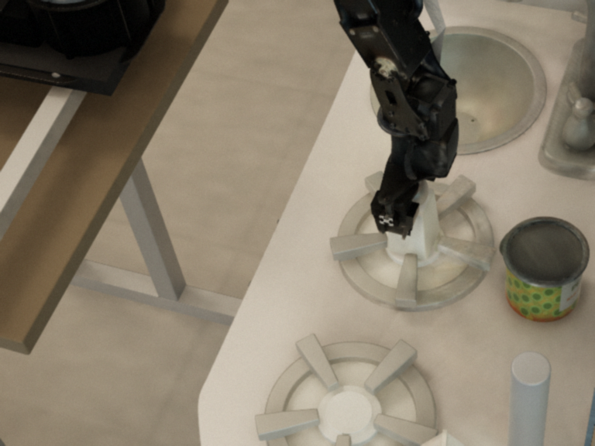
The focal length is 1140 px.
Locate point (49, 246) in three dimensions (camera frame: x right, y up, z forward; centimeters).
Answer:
(-19.5, -1.9, 89.6)

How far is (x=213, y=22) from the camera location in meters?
1.047

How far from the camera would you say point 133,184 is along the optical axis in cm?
132.9

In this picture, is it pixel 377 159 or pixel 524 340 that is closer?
pixel 524 340

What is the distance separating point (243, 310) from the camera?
0.945 metres

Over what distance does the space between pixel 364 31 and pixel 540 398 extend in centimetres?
26.4

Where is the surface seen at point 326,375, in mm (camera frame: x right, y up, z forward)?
(22, -117, 874)

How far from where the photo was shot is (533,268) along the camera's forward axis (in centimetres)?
87.1

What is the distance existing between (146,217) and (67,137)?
42.1cm

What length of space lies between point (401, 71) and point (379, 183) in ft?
0.743

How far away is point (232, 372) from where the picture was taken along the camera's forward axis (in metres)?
0.910

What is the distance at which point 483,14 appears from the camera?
111.9 centimetres

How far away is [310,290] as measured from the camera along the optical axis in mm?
949

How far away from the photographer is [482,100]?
1119 millimetres

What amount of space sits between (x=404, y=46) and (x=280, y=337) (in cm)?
28.3

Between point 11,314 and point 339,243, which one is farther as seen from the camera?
point 339,243

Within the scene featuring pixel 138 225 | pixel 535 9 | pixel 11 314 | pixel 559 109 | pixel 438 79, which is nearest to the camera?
pixel 438 79
